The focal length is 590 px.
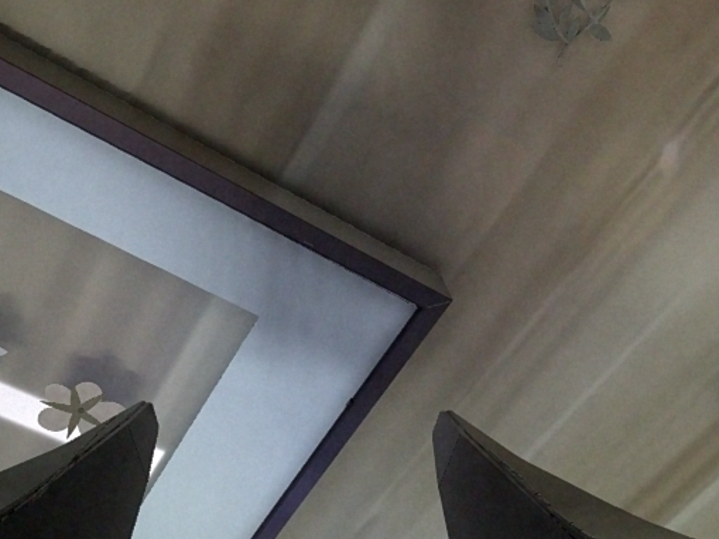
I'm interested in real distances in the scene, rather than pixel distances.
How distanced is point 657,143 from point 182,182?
17.3 centimetres

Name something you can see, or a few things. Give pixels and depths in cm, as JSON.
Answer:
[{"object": "pressed star flower", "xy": [71, 415], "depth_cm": 23.2}]

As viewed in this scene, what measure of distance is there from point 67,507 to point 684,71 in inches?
9.12

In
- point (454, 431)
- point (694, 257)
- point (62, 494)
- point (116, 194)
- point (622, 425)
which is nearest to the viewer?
point (62, 494)

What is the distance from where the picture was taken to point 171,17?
0.643ft

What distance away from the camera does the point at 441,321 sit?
0.826 ft

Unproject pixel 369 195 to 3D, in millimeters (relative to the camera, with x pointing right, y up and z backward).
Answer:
(4, 28, -227)

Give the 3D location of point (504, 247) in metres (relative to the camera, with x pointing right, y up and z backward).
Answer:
(0.058, 0.009, -0.240)

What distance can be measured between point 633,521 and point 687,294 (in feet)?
0.660

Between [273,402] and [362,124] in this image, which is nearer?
[362,124]

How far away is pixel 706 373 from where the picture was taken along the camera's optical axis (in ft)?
0.899

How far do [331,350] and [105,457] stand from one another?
12.7cm

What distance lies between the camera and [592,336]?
261 mm

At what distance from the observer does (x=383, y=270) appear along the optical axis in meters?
0.213

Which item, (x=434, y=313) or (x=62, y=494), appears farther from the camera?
(x=434, y=313)

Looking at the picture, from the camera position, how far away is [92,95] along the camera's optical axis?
192 millimetres

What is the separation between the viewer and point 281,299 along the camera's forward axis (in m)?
0.219

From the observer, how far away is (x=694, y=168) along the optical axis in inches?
9.19
